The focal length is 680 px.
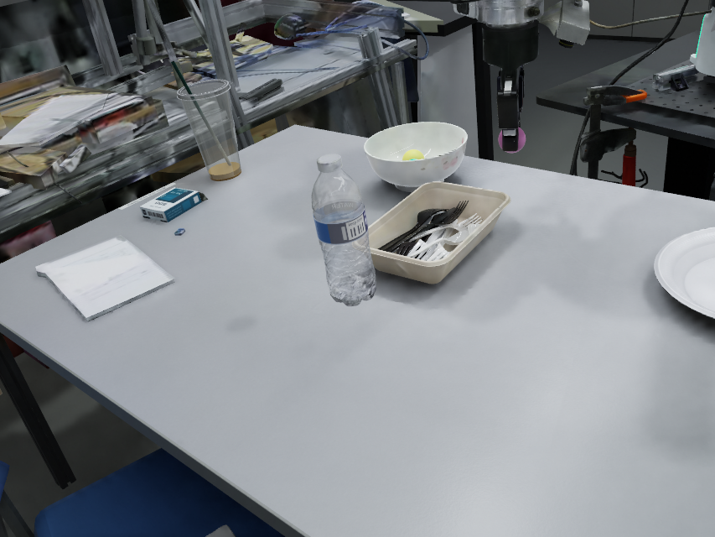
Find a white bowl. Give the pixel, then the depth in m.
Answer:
(438,164), 1.091 m

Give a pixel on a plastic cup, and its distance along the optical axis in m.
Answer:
(206, 116), 1.245 m

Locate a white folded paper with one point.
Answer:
(95, 278)

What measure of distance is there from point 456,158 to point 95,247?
1.997ft

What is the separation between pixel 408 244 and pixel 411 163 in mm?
193

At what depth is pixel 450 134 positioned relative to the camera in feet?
3.935

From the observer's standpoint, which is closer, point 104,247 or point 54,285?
point 54,285

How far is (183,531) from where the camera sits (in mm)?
993

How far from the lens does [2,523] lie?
3.603ft

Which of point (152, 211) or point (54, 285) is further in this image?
point (152, 211)

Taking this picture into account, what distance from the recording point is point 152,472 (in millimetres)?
1102

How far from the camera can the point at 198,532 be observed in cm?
98.7

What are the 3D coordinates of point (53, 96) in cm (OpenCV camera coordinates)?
(-74.5, -42.3, 169.5)

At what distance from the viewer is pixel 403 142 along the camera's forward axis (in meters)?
1.235

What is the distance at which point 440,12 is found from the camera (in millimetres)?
2243

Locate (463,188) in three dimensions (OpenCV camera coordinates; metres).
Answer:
(0.161, -0.122, 1.032)

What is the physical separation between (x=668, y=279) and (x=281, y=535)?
619 mm

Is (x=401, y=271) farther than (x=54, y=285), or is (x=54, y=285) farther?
(x=54, y=285)

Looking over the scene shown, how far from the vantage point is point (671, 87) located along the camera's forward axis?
1205 millimetres

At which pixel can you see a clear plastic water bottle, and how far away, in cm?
(339, 196), 80.1 cm

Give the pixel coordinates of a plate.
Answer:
[712, 278]

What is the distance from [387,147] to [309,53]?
110.5 centimetres
